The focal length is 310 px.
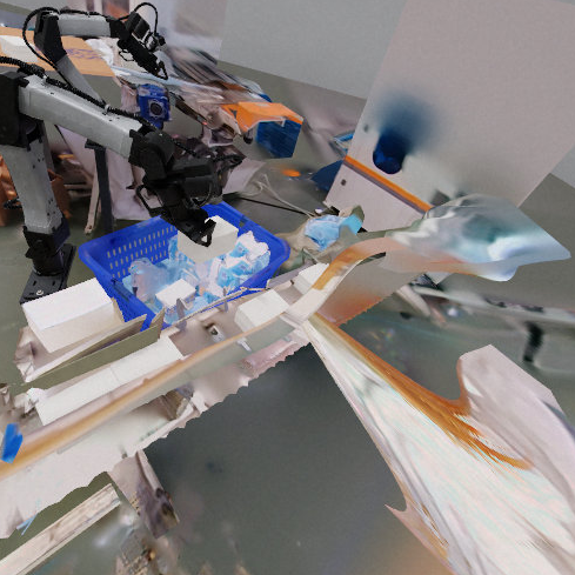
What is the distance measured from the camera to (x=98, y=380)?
61.0 cm

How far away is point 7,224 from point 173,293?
1601 millimetres

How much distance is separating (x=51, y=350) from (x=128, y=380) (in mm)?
164

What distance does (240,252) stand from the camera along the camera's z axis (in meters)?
1.41

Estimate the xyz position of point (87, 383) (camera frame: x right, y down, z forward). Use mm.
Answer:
(-406, 193, 599)

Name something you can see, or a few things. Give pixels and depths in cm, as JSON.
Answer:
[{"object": "wrapped pack", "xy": [225, 272], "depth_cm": 134.0}, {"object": "crumpled blue wrapper", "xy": [144, 269], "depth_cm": 122.5}]

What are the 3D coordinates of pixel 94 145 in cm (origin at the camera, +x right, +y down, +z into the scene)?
(-82.3, -59.9, 122.2)

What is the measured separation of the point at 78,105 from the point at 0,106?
115 millimetres

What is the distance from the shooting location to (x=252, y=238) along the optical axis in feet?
4.66

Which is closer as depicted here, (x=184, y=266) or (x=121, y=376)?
(x=121, y=376)

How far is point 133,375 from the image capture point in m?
0.64

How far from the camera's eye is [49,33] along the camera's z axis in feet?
3.06

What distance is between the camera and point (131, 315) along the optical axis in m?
1.10

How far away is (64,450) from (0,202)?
2038 millimetres

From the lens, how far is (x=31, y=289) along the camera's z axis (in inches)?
26.95

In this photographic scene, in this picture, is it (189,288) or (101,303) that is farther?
(189,288)

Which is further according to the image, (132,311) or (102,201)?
(102,201)

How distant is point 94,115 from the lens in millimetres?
489
